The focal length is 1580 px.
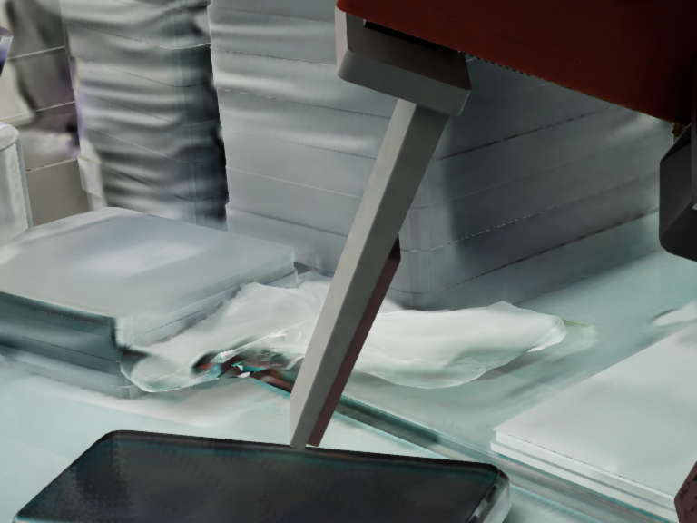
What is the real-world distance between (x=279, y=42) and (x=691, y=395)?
9.98 inches

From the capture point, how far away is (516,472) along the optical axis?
584 mm

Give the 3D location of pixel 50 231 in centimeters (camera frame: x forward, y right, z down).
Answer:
(78.5, -14.8, -1.5)

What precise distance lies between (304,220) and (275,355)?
0.322 feet

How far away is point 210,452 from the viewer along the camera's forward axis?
575 millimetres

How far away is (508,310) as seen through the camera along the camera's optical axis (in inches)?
26.06

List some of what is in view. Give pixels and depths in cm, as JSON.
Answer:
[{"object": "crumpled plastic film", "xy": [229, 332], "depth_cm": 66.3}]

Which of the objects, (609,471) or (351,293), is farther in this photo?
(609,471)

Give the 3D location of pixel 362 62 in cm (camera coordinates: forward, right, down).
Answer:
(30.5, 0.3, -3.8)

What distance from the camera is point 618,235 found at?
0.777 metres

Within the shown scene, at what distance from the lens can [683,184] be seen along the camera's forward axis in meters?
0.298

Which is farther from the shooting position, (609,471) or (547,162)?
(547,162)

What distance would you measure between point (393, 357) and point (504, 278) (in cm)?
12.0

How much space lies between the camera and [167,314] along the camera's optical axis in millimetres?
672

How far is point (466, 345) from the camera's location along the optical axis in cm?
63.3

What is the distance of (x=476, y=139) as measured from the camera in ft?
2.308

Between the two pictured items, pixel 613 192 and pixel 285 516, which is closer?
pixel 285 516

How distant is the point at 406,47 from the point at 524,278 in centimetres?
43.4
